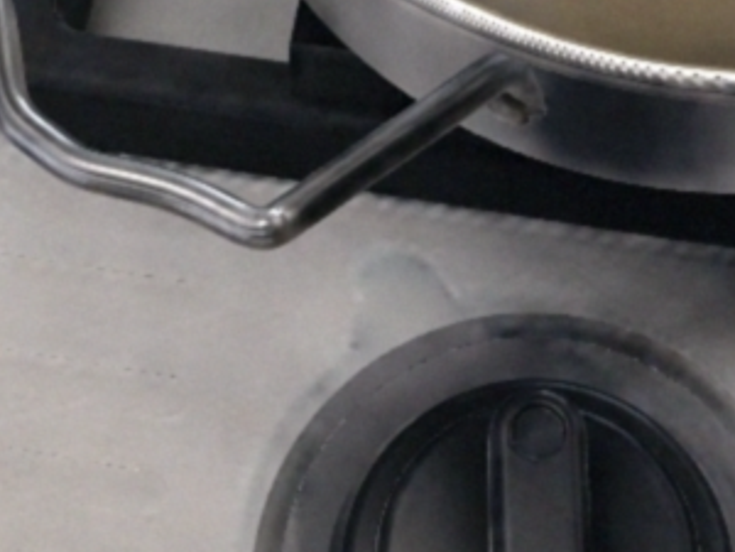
[request] Give an estimate of the distance between the point at (466, 334) and the stove knob located at (483, 531). [cm]
[reply] 2.5 centimeters.
[request] The point at (589, 138) from the point at (148, 236), distance in cm?
[reply] 5.3 centimeters.
[request] What's the camera's distance to the point at (317, 406) in cm?
[reply] 15.8 centimeters.
[request] the camera and the point at (466, 334) more than 20 centimeters apart?
[reply] No.
[request] I need to know which is nearer the camera, the point at (589, 138) or the point at (148, 236).
[reply] The point at (589, 138).
[request] I'd like the distance from the camera to the stove knob located at (483, 531). [cm]
[reply] 13.8 centimeters.
[request] Which is the more distant of the point at (425, 545) and the point at (476, 13)?
[reply] The point at (425, 545).
